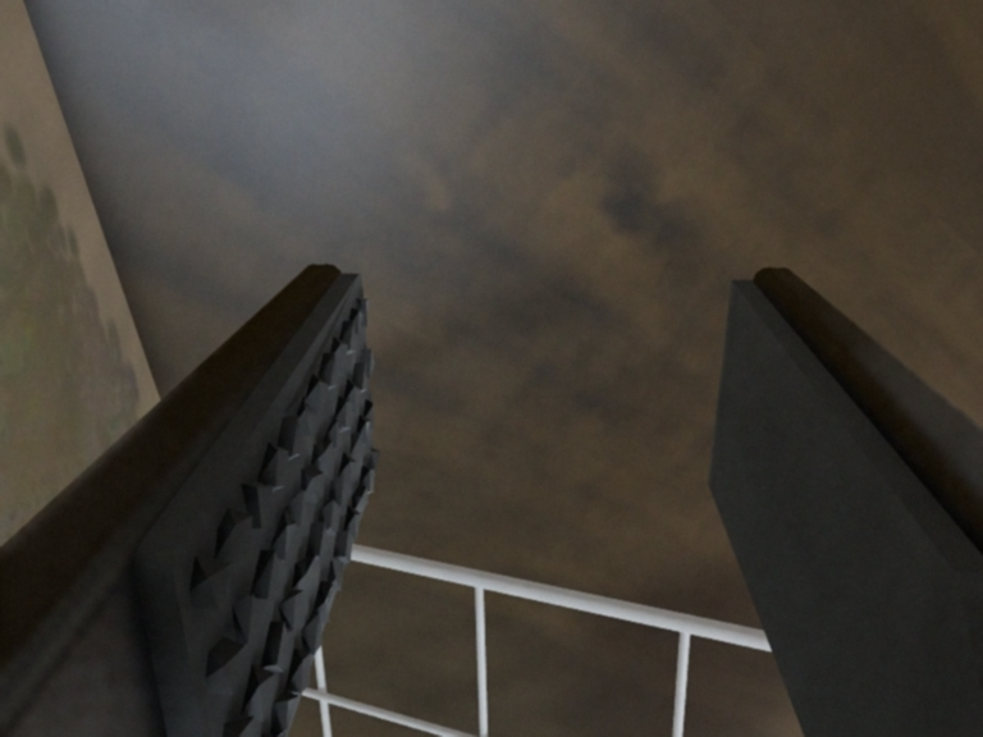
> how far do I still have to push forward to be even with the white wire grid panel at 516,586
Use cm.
7.6 cm.
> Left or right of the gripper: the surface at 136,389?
Looks like left.
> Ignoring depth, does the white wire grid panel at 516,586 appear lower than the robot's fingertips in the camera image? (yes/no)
Yes.
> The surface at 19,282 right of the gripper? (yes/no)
no
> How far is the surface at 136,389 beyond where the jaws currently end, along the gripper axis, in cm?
11.5 cm ahead.
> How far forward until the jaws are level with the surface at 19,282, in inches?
Close to 2.2 in.
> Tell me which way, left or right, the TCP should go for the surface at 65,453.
Going by the photo, left.
